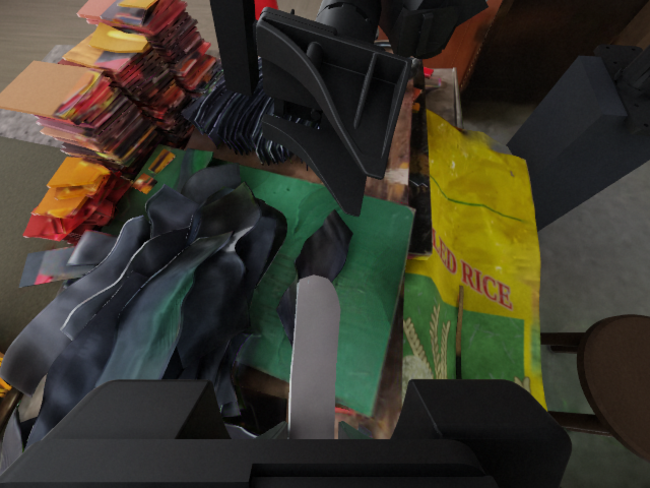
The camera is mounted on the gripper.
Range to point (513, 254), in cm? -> 41 centimetres.
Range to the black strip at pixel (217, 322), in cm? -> 23 centimetres.
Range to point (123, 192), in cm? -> 34 centimetres.
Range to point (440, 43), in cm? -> 25 centimetres.
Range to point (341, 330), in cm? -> 27 centimetres.
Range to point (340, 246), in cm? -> 29 centimetres.
